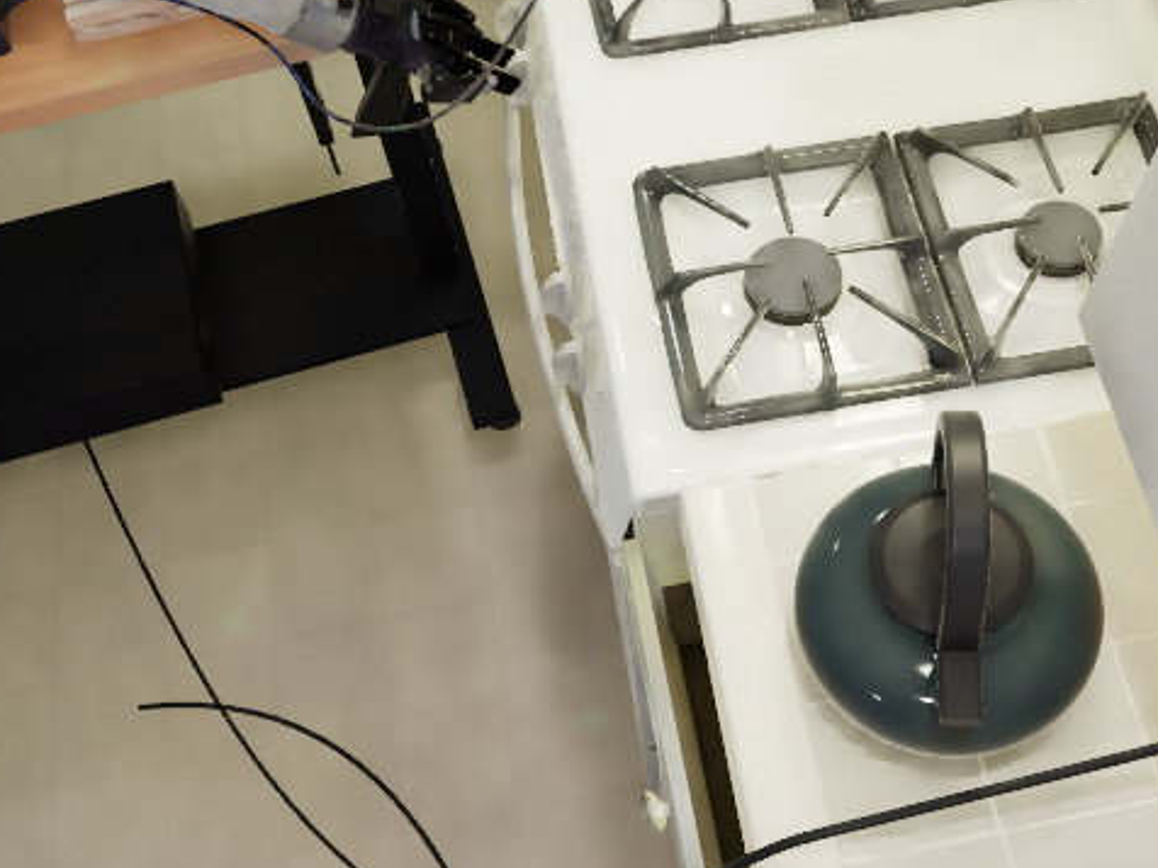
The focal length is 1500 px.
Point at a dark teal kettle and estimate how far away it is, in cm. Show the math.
Location: (942, 713)
Edges: (850, 491), (1046, 729)
Size in the image = √((1046 − 850)² + (729 − 491)²) = 308 px
Actual size ≈ 20.2 cm
Depth = focal length × actual size ÷ size in the image = 1500 × 20.2 ÷ 308 = 98.4 cm
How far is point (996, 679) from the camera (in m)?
0.95
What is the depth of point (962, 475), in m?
0.89
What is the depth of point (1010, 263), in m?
1.25
